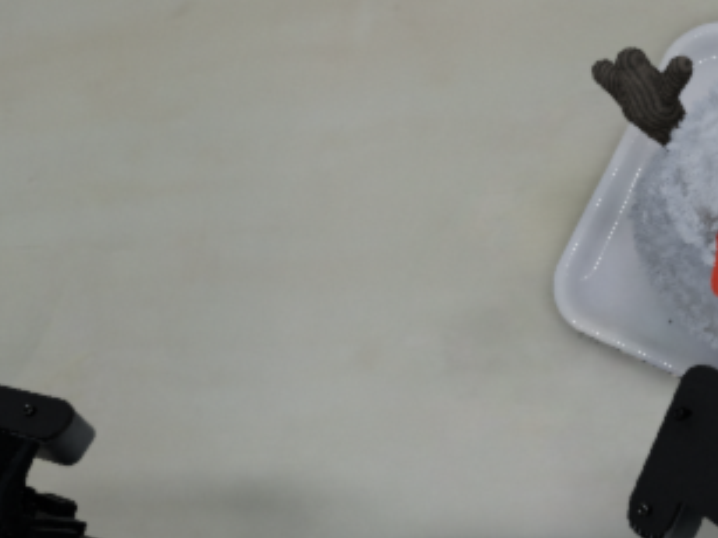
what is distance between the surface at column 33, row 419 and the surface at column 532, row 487 0.268 meters
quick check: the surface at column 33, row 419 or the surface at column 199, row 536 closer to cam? the surface at column 33, row 419
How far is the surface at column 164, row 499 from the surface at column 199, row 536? 0.037 meters
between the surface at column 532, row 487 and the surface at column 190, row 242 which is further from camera the surface at column 190, row 242
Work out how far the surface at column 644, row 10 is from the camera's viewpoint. 0.684 meters
